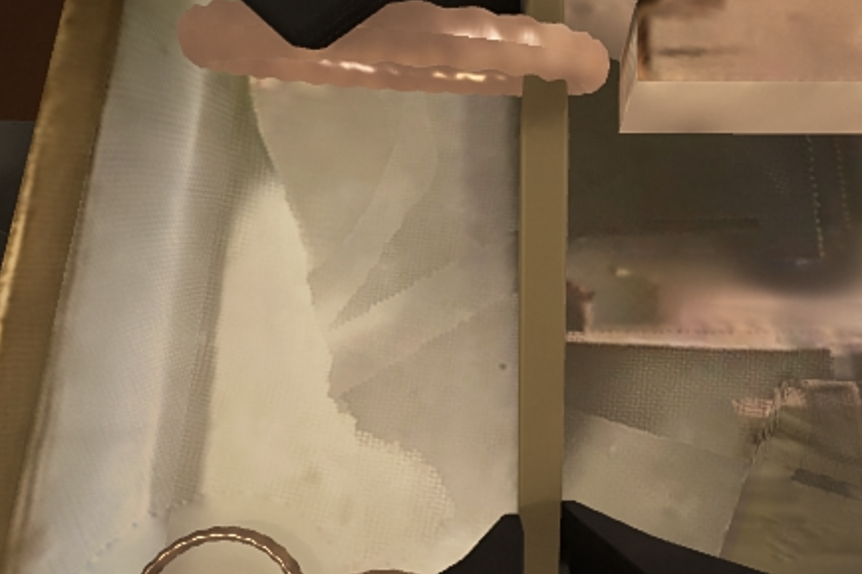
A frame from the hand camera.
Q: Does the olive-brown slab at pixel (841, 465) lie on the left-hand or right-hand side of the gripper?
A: right
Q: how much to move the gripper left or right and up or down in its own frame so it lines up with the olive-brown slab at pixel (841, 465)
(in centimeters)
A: right: 9.4 centimetres and down: 1.3 centimetres
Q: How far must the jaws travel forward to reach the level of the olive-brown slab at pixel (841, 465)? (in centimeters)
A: about 5.8 centimetres
